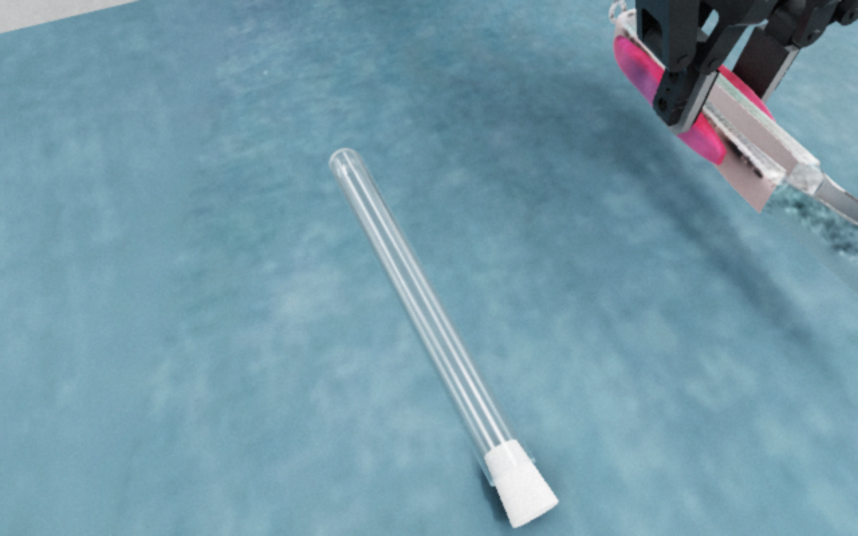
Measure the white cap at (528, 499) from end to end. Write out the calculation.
Real size ≈ 1.9 cm
Endpoints: (513, 469), (537, 516)
Apparent size = √((537 − 513)² + (516 − 469)²) = 53 px
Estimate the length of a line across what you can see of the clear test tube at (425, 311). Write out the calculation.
Real size ≈ 1.9 cm
Endpoints: (407, 322), (444, 302)
Apparent size = √((444 − 407)² + (322 − 302)²) = 42 px
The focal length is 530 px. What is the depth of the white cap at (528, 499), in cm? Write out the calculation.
Depth = focal length × real size ÷ apparent size = 530 × 1.9 ÷ 53 = 19.0 cm
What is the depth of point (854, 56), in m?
0.36
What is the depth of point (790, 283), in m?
0.26
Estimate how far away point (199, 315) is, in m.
0.26
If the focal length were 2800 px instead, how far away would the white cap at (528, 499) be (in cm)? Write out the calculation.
Depth = focal length × real size ÷ apparent size = 2800 × 1.9 ÷ 53 = 100.4 cm
